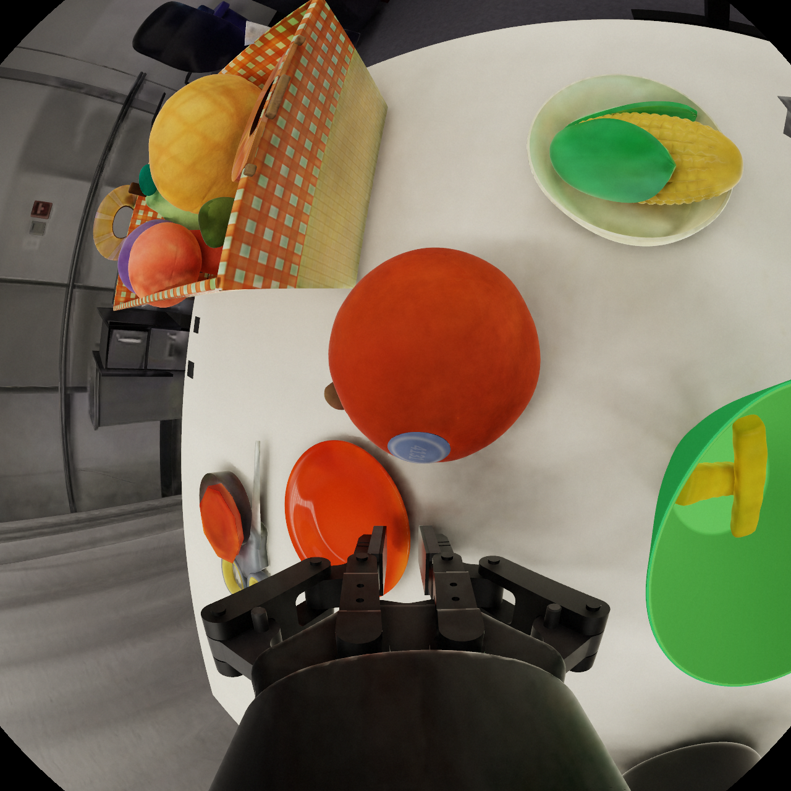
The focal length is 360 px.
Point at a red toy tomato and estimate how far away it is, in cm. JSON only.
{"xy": [417, 376], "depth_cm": 10.1}
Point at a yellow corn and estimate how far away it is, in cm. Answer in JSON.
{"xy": [680, 163], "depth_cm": 6.8}
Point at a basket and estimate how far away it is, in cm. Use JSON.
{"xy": [328, 120], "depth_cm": 14.5}
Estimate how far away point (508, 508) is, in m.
0.156
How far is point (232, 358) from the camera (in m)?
0.294
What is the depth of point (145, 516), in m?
1.431
